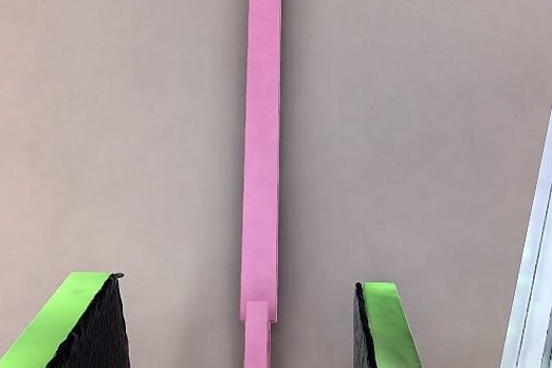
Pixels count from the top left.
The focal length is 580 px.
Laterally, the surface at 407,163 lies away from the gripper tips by 45 millimetres right.
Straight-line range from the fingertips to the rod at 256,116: 87 millimetres.
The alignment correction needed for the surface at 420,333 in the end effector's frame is 46 millimetres right and 28 millimetres down.
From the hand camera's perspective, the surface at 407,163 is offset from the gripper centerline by 18 millimetres up.
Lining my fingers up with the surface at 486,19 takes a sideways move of 74 millimetres right.
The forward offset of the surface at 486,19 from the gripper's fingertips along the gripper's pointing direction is 111 millimetres.
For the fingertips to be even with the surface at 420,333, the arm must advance 60 millimetres.
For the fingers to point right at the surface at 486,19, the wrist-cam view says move up.
